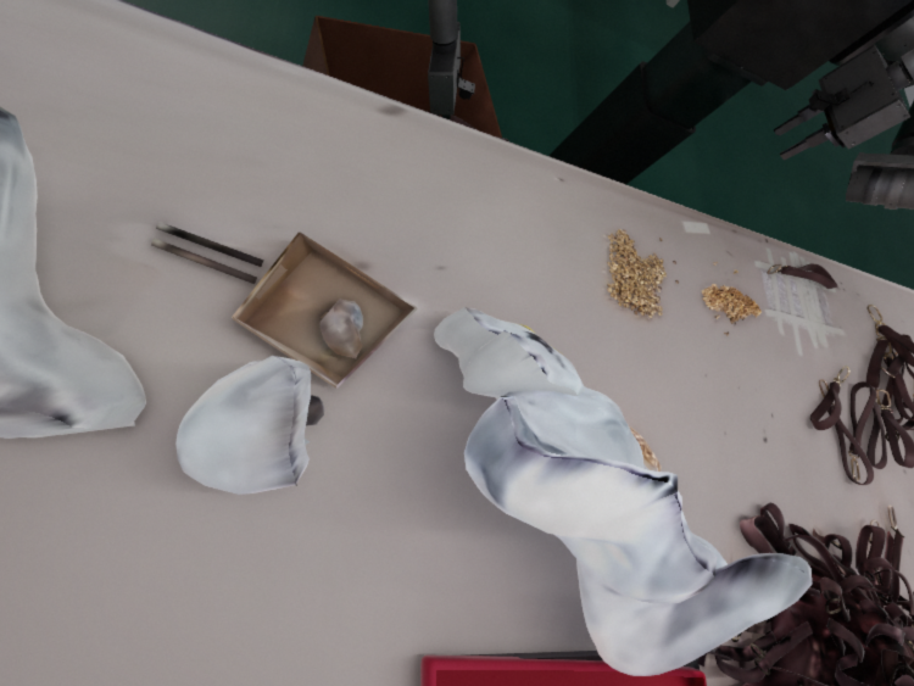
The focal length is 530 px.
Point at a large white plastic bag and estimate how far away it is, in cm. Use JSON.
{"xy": [620, 511], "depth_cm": 44.4}
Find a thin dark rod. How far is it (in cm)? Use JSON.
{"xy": [159, 227], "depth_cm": 61.5}
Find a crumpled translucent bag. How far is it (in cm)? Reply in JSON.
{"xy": [334, 332], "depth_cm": 62.6}
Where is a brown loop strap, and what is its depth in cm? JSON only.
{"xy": [836, 388], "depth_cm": 105.0}
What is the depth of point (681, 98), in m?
1.176
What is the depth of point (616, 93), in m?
1.323
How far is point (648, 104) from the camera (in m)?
1.216
